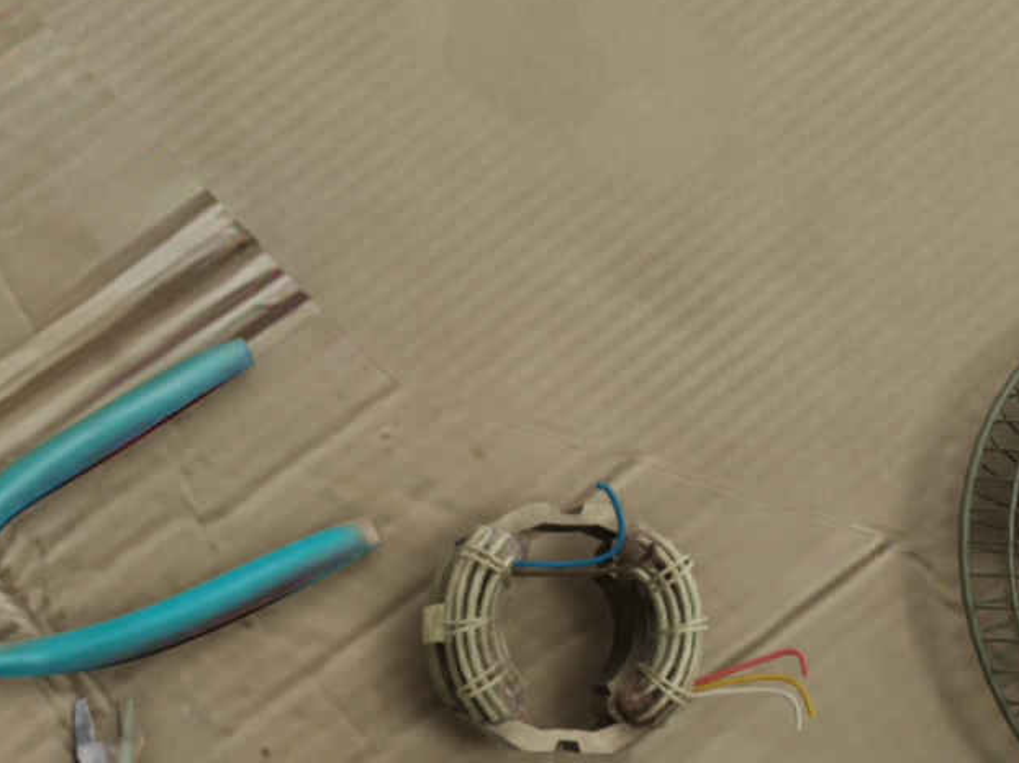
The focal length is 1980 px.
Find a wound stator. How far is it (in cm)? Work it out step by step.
Location: (474, 609)
Endpoints: (596, 504), (627, 743)
Span in the image = √((627 - 596)² + (743 - 504)²) = 241 px
Actual span ≈ 8.5 cm
Depth = focal length · actual span / span in the image = 1980 · 8.5 / 241 = 69.8 cm
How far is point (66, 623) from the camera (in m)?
0.73
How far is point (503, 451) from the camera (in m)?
0.76
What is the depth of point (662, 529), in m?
0.76
